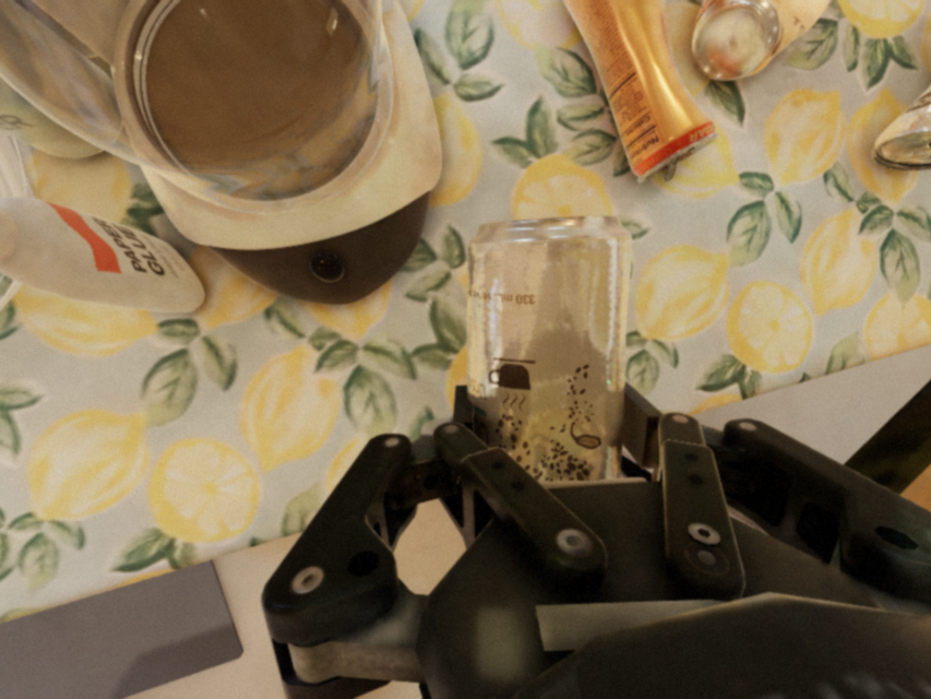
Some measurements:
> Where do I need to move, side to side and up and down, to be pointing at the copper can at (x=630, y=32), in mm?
right: 69 mm and up: 194 mm
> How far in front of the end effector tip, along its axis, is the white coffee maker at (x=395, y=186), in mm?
89 mm
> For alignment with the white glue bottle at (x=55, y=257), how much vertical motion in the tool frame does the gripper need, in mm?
up: 64 mm
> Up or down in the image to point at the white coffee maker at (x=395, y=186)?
up
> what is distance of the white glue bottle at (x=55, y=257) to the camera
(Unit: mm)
159 mm
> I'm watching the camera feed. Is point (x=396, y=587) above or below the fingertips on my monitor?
below
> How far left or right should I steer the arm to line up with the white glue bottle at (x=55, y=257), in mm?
left: 215 mm
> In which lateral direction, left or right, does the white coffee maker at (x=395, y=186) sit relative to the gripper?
left
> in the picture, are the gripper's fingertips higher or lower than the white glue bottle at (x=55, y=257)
lower
